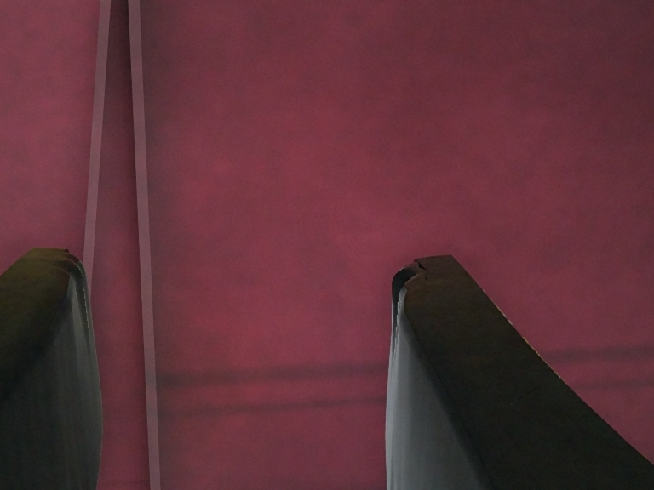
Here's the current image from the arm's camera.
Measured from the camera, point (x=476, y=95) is 11.8 cm away.
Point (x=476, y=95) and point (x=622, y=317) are 3.4 cm apart.
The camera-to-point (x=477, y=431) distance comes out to 6.3 cm.
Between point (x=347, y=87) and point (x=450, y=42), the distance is 1.3 cm.
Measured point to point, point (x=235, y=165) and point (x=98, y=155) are 1.6 cm apart.
